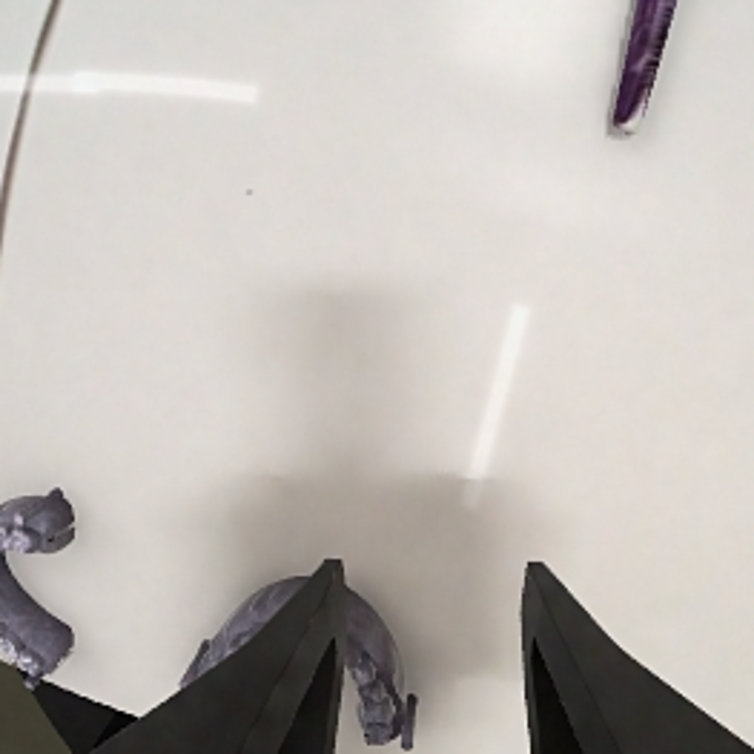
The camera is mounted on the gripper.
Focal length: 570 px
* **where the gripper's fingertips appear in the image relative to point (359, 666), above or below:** above
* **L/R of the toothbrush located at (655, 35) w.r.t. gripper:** right
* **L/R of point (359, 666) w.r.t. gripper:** left
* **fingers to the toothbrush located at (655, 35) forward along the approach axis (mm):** 98
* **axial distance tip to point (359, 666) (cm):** 3.1
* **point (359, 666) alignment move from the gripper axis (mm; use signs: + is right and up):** -25, -71
